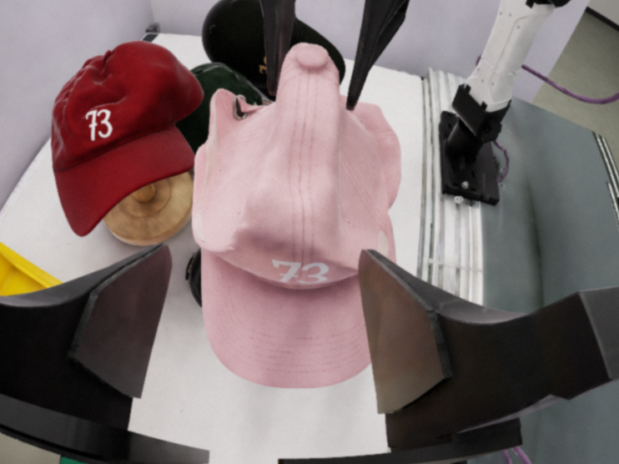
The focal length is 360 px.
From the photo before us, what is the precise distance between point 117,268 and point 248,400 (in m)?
0.37

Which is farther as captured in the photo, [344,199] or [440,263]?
[440,263]

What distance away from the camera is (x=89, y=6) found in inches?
20.84

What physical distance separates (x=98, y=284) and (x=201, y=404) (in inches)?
15.03

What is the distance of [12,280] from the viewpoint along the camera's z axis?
42.7 centimetres

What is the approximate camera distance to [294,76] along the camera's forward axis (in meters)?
0.14

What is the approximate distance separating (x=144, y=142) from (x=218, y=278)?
19.7cm

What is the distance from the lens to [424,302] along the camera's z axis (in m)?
0.09

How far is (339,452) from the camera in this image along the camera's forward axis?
1.286 ft

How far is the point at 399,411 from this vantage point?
0.336 feet

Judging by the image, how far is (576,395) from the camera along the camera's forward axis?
35mm

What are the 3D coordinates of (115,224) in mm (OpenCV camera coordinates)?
(-288, -9, 479)

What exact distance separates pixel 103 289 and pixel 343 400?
40.7cm

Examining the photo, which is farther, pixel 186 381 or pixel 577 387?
pixel 186 381

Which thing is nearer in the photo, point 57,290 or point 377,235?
point 57,290

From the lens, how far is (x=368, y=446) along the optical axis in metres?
0.40

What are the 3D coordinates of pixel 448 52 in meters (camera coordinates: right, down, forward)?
(0.342, -0.420, 0.738)
